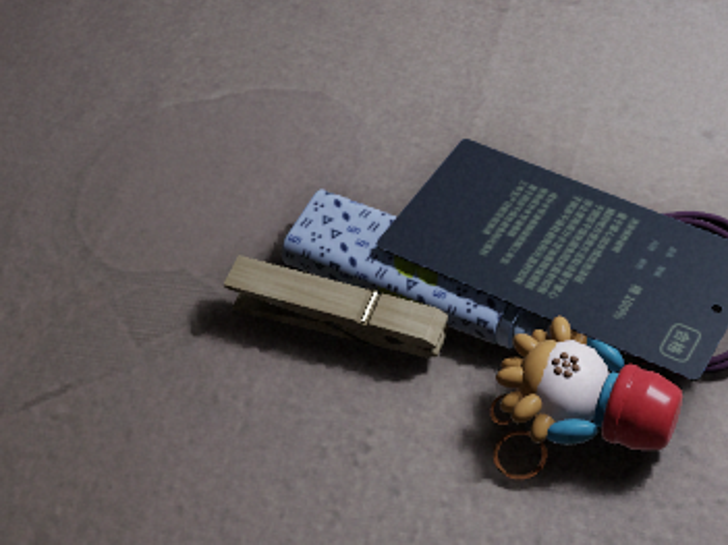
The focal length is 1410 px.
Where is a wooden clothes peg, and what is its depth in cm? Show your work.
Pixel: (295, 301)
Edge pixels: (226, 278), (445, 337)
Apparent size = sqrt((445 - 226)^2 + (337 - 278)^2) = 227 px
Real size: about 6.4 cm
Depth = focal length * real size / apparent size = 1410 * 6.4 / 227 = 39.8 cm
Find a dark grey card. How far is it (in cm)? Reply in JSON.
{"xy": [583, 257], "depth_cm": 39.3}
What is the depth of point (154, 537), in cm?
36.3
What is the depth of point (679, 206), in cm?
41.6
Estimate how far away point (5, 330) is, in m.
0.400
